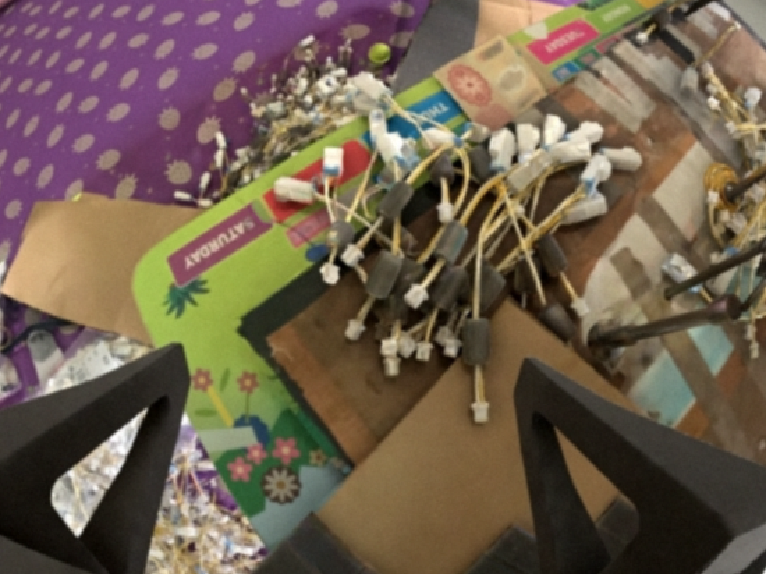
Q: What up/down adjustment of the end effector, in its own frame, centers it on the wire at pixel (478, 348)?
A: You'd move 3.9 cm down.
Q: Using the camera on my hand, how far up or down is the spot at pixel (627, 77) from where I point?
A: Shift 7.1 cm up to line up.
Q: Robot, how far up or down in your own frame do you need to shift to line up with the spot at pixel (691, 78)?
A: Nudge it 7.8 cm up.
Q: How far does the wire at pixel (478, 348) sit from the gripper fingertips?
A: About 8.6 cm straight-line.
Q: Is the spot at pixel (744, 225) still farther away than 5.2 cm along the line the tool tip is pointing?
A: Yes.
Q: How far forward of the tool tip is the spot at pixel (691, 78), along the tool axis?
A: 17.0 cm.
